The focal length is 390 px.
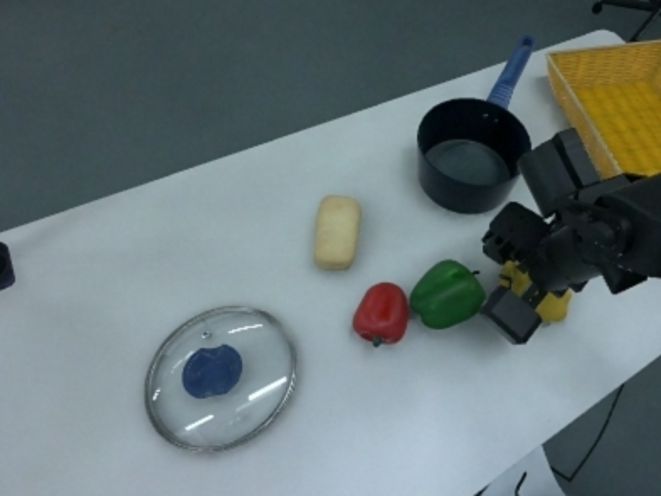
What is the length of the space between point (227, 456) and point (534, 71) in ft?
2.690

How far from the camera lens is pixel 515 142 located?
0.560m

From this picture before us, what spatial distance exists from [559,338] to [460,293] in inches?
6.44

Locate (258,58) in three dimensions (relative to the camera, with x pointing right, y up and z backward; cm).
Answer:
(-27.0, 86.7, -196.3)

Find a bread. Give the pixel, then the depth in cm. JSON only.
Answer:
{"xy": [338, 227], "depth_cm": 54.4}

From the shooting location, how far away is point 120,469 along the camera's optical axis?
19.11 inches

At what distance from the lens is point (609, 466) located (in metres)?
0.944

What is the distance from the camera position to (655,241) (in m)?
0.201

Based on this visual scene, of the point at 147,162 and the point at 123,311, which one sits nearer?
the point at 123,311

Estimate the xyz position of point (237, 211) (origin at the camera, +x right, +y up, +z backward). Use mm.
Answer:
(-116, 53, -630)

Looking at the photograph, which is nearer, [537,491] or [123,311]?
[123,311]

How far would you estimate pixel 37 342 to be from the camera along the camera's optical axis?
0.574 meters

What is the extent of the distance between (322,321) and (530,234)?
0.290 meters

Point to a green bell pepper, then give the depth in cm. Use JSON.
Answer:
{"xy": [454, 298], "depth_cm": 45.5}

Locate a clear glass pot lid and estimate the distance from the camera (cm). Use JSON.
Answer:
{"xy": [217, 392], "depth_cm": 46.5}

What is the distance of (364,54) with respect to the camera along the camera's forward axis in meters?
1.916

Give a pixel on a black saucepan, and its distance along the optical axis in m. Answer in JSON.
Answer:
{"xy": [465, 145], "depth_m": 0.632}

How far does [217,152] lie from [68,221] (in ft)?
3.644

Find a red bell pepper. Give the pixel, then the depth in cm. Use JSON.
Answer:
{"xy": [386, 313], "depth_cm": 45.8}

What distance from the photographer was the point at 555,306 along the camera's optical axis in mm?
438

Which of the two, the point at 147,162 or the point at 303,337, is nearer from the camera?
the point at 303,337

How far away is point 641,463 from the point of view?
0.928 m
